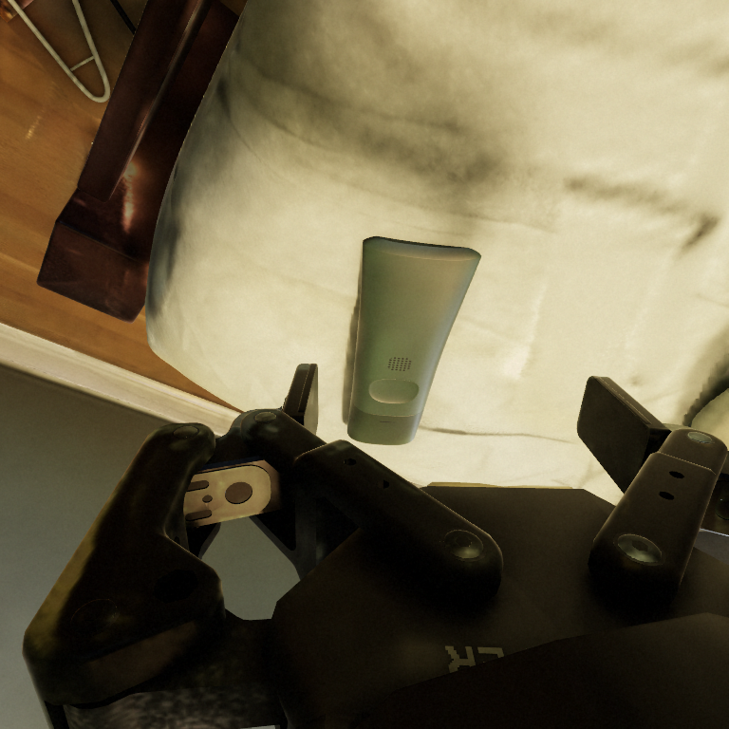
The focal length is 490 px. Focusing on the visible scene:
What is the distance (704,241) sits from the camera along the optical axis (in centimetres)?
19.9

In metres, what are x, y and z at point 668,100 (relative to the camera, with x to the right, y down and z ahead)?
(0.096, -0.084, 0.154)

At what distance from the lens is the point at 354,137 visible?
0.564 feet

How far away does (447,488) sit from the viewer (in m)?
0.096

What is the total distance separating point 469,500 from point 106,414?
151.7 centimetres

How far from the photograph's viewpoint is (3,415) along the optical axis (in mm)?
1243

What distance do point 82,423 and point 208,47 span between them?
109.5 centimetres

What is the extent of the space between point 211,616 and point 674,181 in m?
0.200

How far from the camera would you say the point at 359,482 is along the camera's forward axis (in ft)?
0.281

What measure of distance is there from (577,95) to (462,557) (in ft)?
0.492

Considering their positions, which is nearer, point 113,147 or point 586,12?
point 586,12

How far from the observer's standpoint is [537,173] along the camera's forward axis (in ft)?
0.577

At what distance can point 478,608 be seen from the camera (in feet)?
0.227

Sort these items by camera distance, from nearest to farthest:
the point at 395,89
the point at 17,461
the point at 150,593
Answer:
the point at 150,593, the point at 395,89, the point at 17,461

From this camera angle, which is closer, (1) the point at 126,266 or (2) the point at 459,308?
(2) the point at 459,308

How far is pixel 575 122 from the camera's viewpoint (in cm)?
16.1

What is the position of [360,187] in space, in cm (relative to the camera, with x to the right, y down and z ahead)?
(-0.2, -6.8, 18.8)
